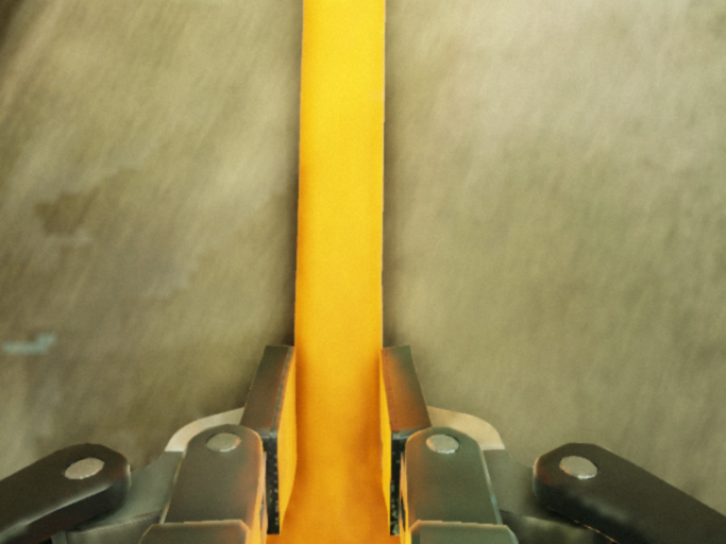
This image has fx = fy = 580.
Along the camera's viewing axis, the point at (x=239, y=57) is 150 millimetres out.
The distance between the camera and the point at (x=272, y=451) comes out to 96 millimetres.
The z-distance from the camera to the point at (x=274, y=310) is 141 millimetres.
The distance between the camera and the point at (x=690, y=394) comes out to 142 millimetres.
